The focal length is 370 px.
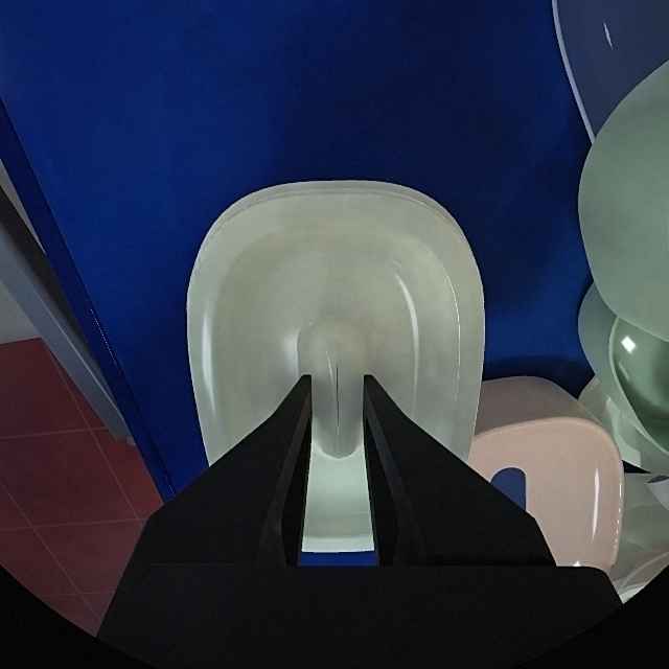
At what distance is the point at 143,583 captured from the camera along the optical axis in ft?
0.17

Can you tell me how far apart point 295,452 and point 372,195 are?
0.07m

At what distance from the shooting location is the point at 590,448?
0.584ft

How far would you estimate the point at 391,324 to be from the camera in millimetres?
126

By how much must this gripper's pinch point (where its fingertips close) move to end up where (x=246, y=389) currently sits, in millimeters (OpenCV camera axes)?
(-32, 0, -1)

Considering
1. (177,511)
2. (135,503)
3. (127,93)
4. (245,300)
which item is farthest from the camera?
(135,503)

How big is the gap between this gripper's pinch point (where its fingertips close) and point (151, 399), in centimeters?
12.6

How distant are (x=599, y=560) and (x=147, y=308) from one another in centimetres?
26.4

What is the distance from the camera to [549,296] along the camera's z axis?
173 mm

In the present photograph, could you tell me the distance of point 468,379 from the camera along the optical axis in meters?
0.12

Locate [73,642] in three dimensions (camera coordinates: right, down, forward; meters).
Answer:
(-0.009, 0.010, 0.013)

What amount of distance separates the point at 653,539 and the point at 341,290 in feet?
0.84

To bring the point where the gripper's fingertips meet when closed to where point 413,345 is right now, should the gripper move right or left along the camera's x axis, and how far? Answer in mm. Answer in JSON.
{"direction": "right", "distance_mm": 26}

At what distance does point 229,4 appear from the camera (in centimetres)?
13.0

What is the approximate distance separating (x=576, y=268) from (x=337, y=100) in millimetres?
125

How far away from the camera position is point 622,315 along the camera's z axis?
13.0 centimetres

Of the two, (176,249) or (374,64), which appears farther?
(176,249)

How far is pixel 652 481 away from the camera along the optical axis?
0.20m

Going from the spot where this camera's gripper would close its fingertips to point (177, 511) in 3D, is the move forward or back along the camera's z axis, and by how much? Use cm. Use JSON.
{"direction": "back", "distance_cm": 7.2}

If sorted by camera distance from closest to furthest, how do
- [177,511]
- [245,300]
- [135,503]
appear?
[177,511] < [245,300] < [135,503]

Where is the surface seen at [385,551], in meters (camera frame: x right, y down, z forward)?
(0.014, 0.059, 0.101)

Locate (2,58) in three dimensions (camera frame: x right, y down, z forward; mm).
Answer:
(-123, -103, 139)

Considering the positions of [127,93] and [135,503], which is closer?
[127,93]

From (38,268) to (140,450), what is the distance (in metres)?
0.25

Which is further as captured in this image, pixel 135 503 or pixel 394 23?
pixel 135 503

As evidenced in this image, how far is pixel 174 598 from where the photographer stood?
5.0 centimetres

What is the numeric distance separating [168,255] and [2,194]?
300 millimetres
